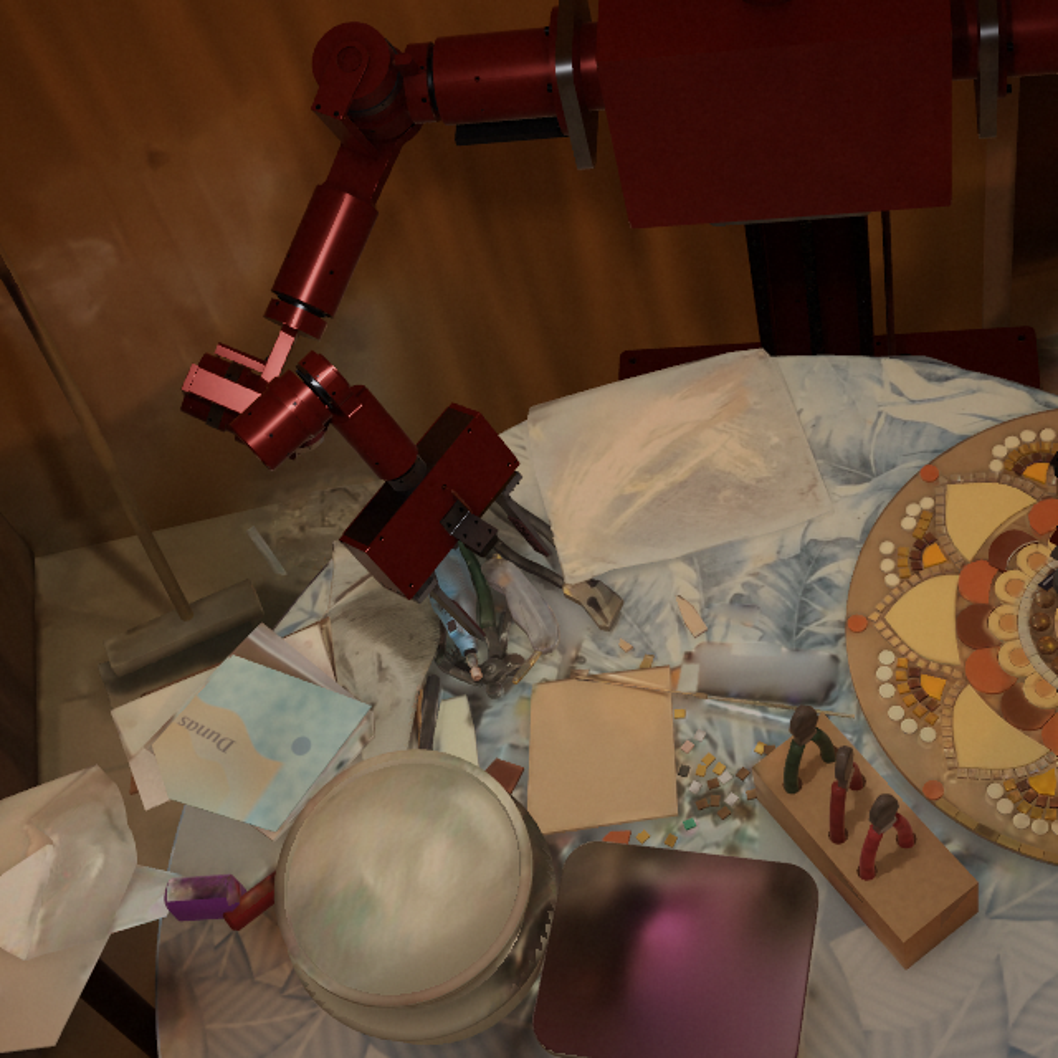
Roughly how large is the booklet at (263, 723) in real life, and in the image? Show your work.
Physical span ≈ 15.8 cm
Edges: (199, 808), (298, 677)
Span in the image = √((298 - 199)² + (808 - 677)²) = 164 px
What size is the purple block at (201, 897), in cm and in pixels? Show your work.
Physical span ≈ 7.3 cm
Edges: (163, 900), (242, 895)
Span in the image = √((242 - 163)² + (900 - 895)²) = 79 px
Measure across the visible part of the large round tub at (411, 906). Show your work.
Physical span ≈ 25.2 cm
Edges: (385, 1039), (442, 752)
Span in the image = √((442 - 385)² + (1039 - 752)²) = 293 px
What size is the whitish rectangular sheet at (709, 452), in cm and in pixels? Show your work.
Physical span ≈ 27.7 cm
Edges: (542, 497), (801, 428)
Span in the image = √((801 - 542)² + (497 - 428)²) = 268 px
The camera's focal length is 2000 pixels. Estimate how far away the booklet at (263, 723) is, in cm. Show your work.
Depth = focal length × physical span / span in the image = 2000 × 15.8 / 164 = 192.7 cm
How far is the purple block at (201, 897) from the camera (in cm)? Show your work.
Depth = focal length × physical span / span in the image = 2000 × 7.3 / 79 = 184.8 cm
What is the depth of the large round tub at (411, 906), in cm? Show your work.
Depth = focal length × physical span / span in the image = 2000 × 25.2 / 293 = 172.0 cm
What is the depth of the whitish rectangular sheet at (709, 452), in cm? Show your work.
Depth = focal length × physical span / span in the image = 2000 × 27.7 / 268 = 206.7 cm
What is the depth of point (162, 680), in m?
2.898
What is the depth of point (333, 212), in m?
1.908
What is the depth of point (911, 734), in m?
1.857
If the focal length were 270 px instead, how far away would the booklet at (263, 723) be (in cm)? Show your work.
Depth = focal length × physical span / span in the image = 270 × 15.8 / 164 = 26.0 cm
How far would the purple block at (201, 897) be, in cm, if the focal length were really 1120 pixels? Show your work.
Depth = focal length × physical span / span in the image = 1120 × 7.3 / 79 = 103.5 cm
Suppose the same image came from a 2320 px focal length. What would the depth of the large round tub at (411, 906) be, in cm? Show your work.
Depth = focal length × physical span / span in the image = 2320 × 25.2 / 293 = 199.5 cm
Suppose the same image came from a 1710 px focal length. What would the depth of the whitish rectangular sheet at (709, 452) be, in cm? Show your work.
Depth = focal length × physical span / span in the image = 1710 × 27.7 / 268 = 176.7 cm
